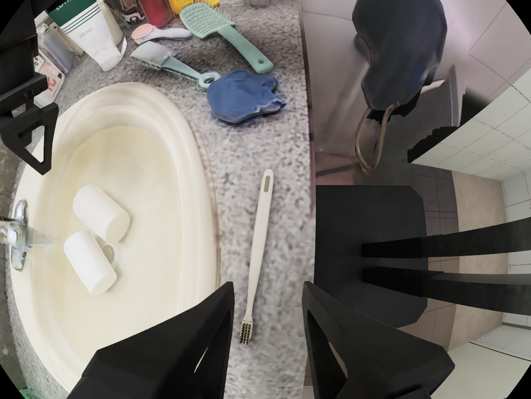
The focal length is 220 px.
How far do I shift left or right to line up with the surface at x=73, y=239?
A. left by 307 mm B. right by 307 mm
A
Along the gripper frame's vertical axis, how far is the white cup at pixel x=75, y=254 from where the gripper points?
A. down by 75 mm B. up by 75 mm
A
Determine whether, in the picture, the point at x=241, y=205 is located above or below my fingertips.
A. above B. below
A
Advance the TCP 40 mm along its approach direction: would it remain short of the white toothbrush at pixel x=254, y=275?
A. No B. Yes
B
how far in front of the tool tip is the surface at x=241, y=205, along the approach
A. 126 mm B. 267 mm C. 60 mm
A
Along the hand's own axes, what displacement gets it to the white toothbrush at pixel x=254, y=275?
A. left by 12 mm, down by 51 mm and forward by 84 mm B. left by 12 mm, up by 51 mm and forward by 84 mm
A
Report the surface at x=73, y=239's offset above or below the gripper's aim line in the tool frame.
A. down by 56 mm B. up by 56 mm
A
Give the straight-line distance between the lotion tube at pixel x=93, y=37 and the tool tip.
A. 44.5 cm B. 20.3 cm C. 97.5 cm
A
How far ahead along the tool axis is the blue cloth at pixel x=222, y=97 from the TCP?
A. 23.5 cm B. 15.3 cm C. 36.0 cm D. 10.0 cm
B
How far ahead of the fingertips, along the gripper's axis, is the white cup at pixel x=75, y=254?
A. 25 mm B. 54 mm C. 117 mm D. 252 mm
C
